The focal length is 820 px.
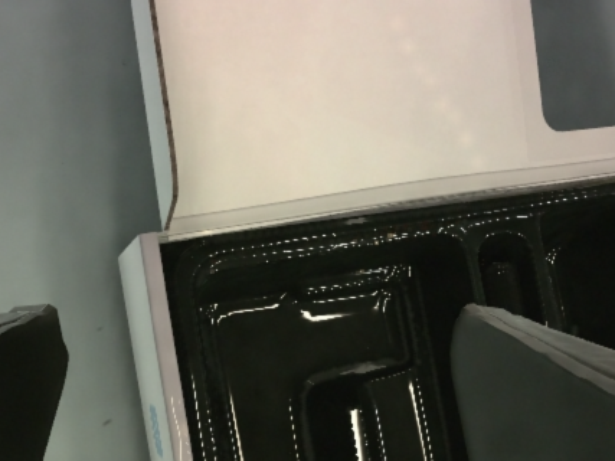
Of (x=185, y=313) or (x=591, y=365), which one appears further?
(x=185, y=313)

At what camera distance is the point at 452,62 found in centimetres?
28.5

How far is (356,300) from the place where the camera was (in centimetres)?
31.7

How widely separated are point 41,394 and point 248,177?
15.7cm

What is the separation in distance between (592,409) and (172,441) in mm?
188

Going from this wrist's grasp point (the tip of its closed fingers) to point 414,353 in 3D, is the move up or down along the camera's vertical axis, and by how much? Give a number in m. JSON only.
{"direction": "down", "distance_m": 0.038}

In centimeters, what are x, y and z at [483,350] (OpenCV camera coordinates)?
(2.2, 1.5, 10.2)

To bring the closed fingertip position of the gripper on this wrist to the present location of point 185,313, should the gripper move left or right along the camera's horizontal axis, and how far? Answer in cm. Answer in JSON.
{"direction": "left", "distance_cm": 3.1}

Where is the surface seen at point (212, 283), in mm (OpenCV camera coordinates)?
(-32, 18, 274)

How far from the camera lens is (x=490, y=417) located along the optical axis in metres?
0.100

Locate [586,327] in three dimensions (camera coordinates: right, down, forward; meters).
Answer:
(0.117, 0.041, 0.348)

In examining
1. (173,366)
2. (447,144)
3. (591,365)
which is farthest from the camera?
(447,144)

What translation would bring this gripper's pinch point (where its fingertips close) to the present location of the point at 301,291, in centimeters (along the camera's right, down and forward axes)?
(0.5, 1.3, 19.4)

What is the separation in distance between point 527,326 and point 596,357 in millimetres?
20

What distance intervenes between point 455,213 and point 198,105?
100mm

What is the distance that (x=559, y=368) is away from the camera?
0.248 ft

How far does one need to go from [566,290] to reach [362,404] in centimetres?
10.9

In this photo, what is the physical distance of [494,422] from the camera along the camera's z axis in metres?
0.098

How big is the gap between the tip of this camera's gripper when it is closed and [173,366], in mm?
139

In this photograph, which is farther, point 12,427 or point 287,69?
point 287,69

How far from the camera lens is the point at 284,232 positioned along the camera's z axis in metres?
0.267

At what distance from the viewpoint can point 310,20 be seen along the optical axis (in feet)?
0.870

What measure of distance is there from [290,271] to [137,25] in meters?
0.101

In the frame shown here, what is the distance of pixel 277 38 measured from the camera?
261 millimetres

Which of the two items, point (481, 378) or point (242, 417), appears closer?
point (481, 378)

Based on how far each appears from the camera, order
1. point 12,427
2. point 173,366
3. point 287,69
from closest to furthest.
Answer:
point 12,427, point 173,366, point 287,69

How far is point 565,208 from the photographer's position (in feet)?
1.023
